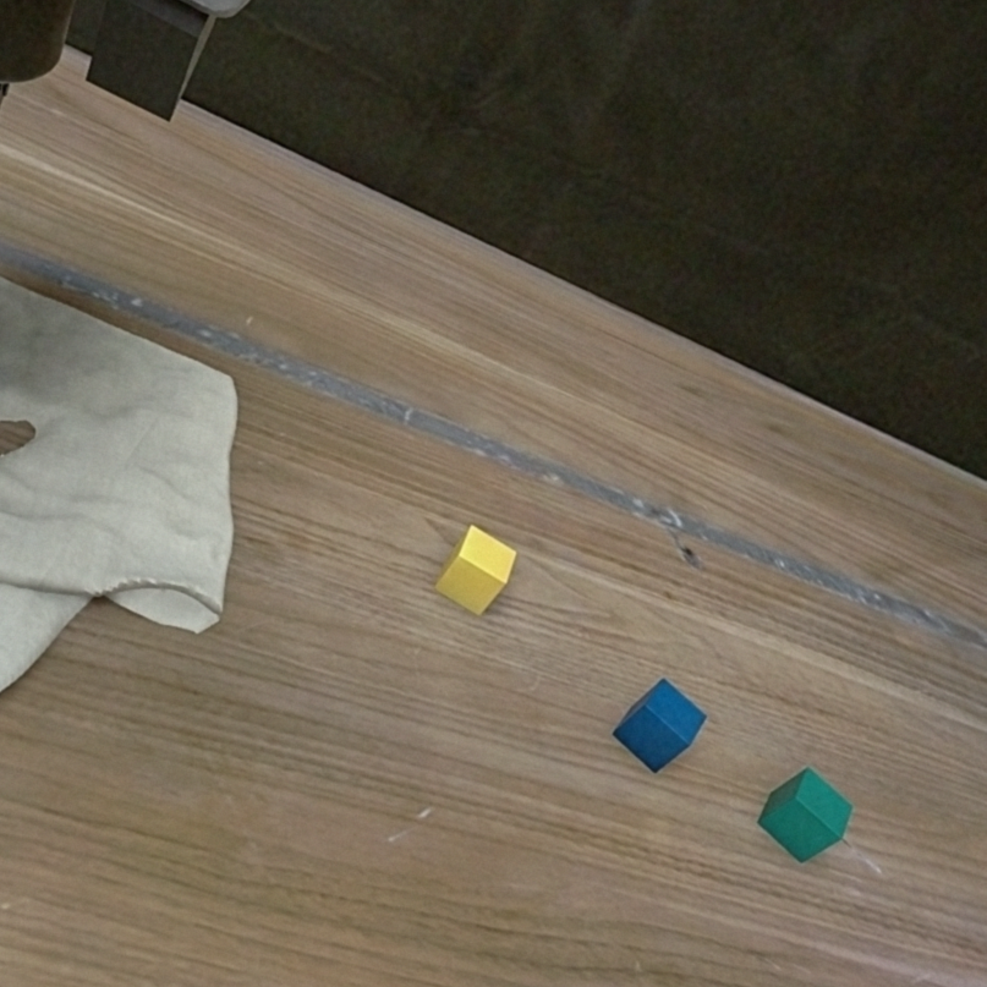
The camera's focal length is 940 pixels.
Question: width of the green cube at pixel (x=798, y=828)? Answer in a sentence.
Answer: The estimated width of the green cube at pixel (x=798, y=828) is 3.5cm.

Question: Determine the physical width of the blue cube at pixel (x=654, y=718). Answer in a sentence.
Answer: To grasp the blue cube at pixel (x=654, y=718), the gripper must open about 3.4cm.

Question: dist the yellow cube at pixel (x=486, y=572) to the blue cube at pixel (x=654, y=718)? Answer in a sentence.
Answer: The blue cube at pixel (x=654, y=718) lies at a distance from the yellow cube at pixel (x=486, y=572) of about 9.4cm.

